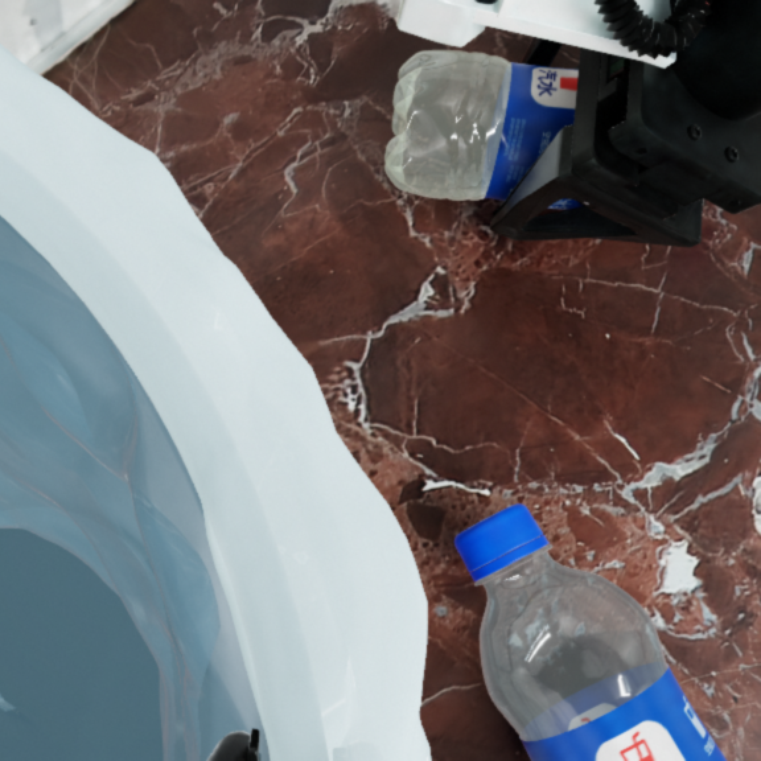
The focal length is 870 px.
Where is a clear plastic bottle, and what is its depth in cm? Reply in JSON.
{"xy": [548, 629], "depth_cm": 28.8}
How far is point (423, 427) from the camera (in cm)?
36.8
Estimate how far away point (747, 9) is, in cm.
26.3
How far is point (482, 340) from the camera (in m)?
0.38
